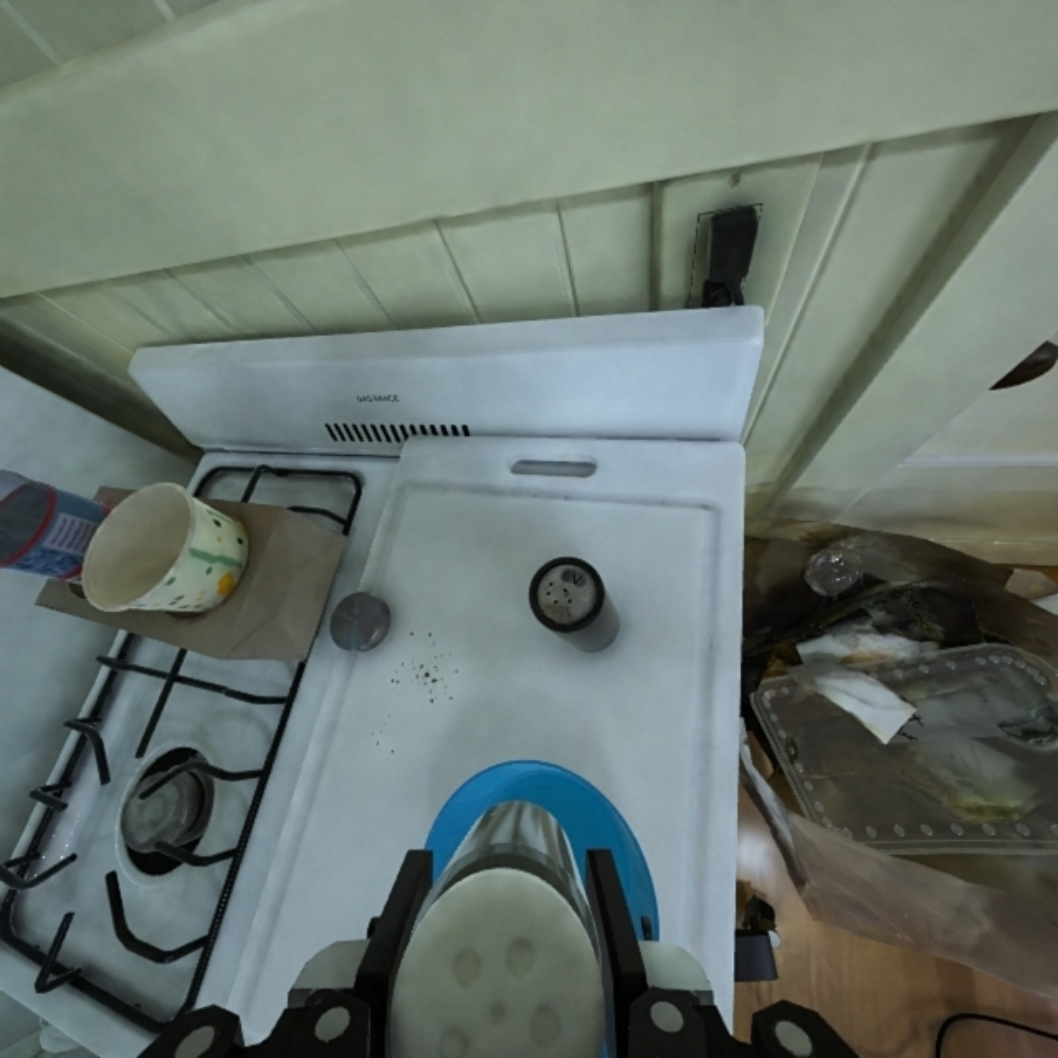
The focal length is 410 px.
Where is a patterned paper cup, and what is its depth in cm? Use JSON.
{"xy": [157, 548], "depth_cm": 31.6}
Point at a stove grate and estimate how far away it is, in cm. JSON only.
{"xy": [124, 1007], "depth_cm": 31.2}
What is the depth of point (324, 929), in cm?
26.0
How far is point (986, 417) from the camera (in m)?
0.557
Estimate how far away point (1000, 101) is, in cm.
17.9
